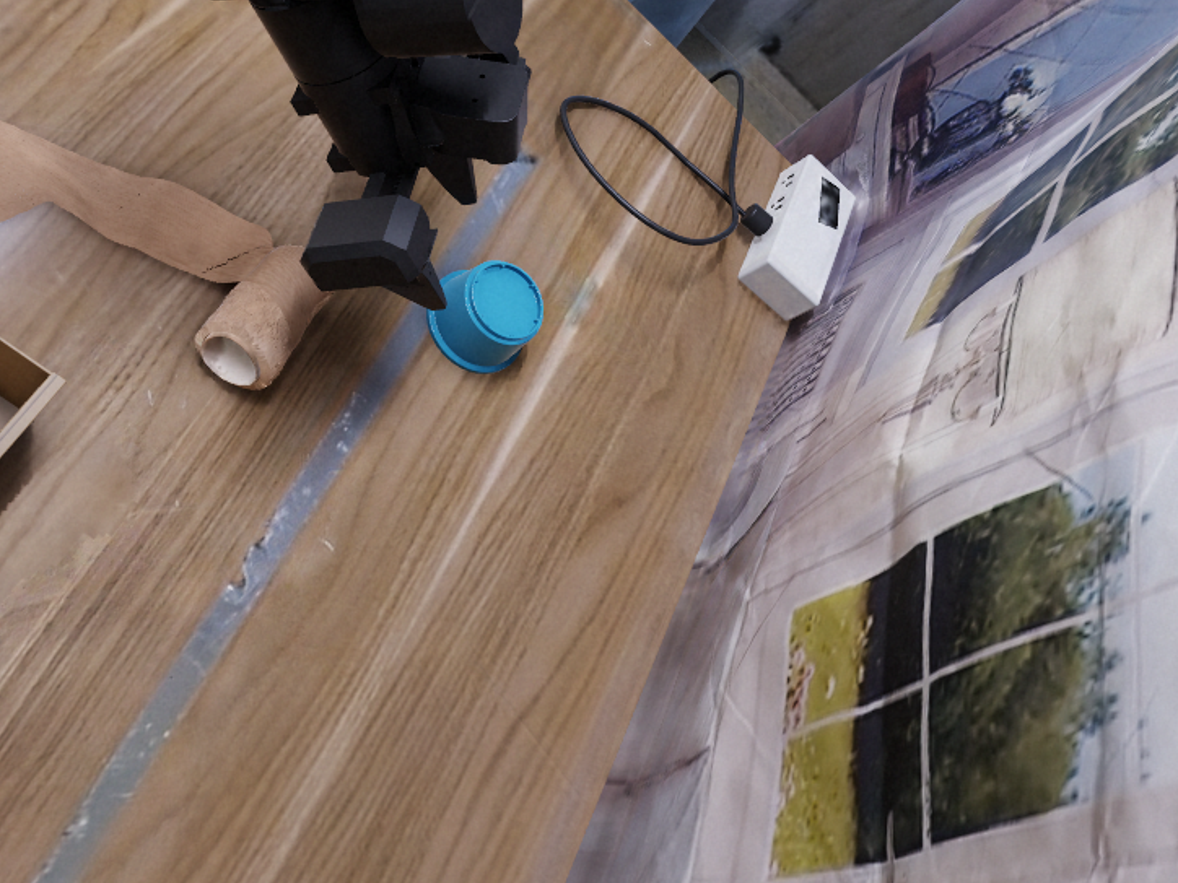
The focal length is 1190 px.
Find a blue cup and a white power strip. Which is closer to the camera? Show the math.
Blue cup: at (498, 321), depth ≈ 79.2 cm
White power strip: at (822, 204), depth ≈ 104.7 cm
Compare the depths: 79.2 < 104.7
Closer: blue cup
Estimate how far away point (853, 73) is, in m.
2.41
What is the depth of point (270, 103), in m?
0.79
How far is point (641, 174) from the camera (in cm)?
98.1
